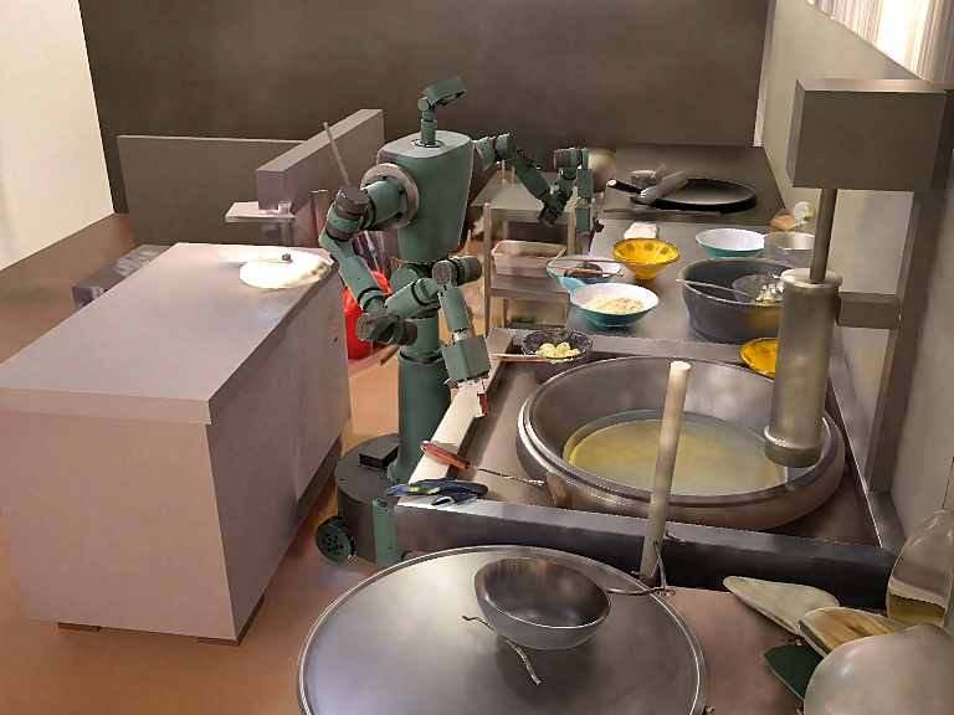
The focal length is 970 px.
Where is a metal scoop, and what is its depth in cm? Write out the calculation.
Pixel: (514, 605)
Endpoints: (478, 603), (610, 603)
Size in pixels = 610 − 478 = 132 px
True size ≈ 21.4 cm
Distance = focal length × true size / size in pixels = 970 × 21.4 / 132 = 157.3 cm
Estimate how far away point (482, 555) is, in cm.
175.6
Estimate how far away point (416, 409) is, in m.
2.838
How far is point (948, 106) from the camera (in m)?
1.566
